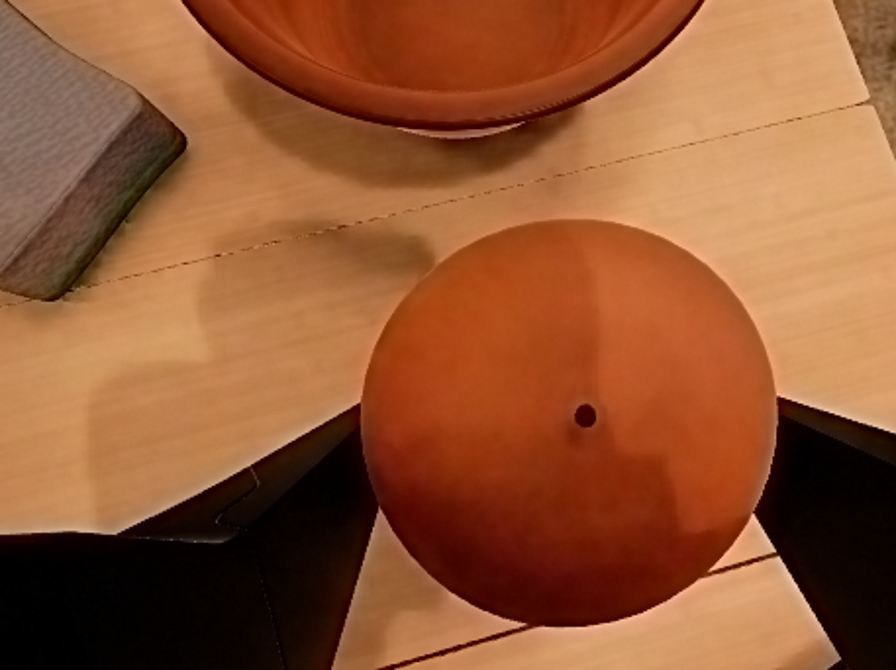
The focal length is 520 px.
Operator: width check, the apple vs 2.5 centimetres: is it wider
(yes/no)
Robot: yes
